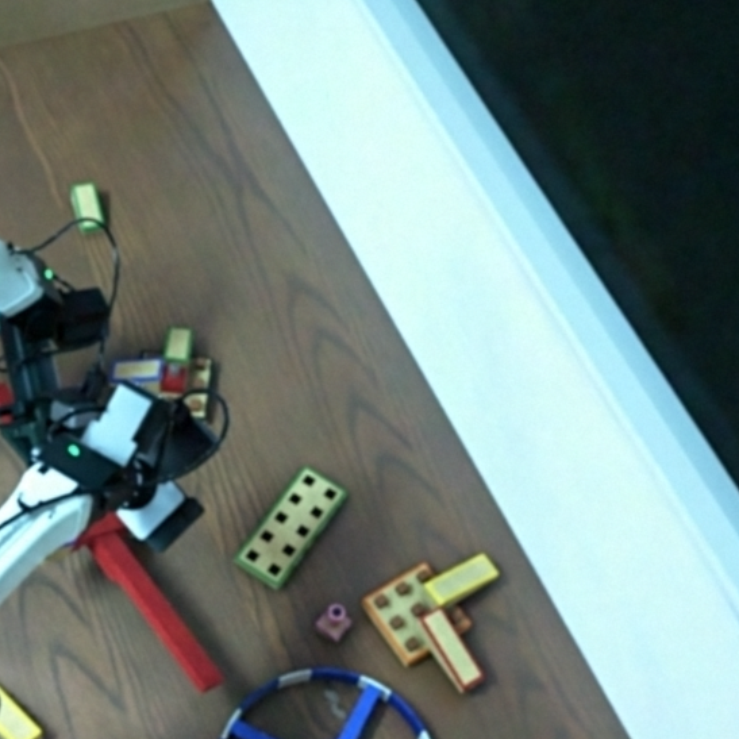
Give me the depth of the orange-bordered plate at 400,596. In m, please.
Answer:
approximately 1.70 m
The plank at 147,597 — depth (m)?
Answer:
approximately 1.59 m
How far off is point 635,191 from whoever took this picture (m)?
Answer:
approximately 1.41 m
